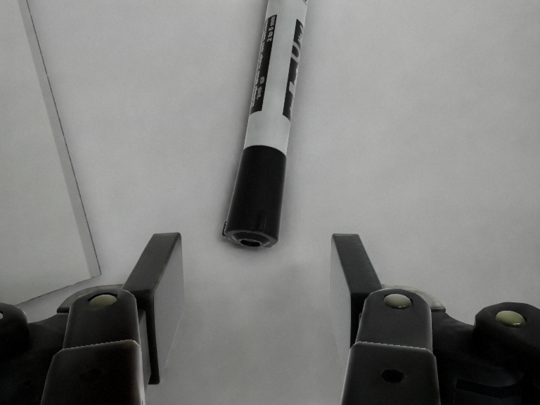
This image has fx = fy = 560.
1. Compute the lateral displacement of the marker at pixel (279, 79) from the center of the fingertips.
right by 0.7 centimetres
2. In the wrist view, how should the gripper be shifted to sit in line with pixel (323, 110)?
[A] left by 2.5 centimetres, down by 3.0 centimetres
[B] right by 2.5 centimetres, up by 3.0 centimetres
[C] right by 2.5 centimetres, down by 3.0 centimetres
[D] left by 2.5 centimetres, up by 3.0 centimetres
B
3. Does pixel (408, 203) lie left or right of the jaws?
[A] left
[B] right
B
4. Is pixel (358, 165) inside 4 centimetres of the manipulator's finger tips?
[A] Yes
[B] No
B
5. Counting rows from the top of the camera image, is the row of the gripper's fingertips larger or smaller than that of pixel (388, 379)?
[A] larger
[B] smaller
B
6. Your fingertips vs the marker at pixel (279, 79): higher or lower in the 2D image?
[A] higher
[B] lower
B
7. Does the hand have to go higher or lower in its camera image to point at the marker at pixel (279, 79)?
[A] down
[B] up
B
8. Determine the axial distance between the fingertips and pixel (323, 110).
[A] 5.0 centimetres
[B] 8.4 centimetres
B
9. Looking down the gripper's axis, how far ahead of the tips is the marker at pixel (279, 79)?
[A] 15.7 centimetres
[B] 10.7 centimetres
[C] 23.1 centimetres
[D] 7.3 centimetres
D
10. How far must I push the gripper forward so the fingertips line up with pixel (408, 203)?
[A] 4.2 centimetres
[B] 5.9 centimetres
B
